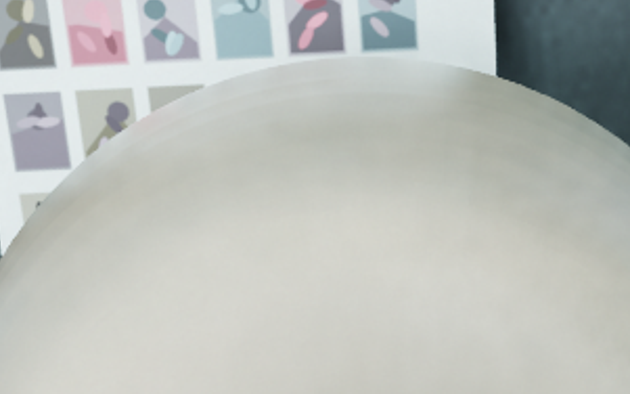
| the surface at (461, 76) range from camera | 194 mm |
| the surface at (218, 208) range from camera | 164 mm |
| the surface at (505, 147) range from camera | 172 mm |
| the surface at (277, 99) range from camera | 183 mm |
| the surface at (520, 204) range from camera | 163 mm |
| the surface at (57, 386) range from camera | 161 mm |
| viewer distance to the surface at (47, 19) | 272 mm |
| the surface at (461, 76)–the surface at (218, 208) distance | 45 mm |
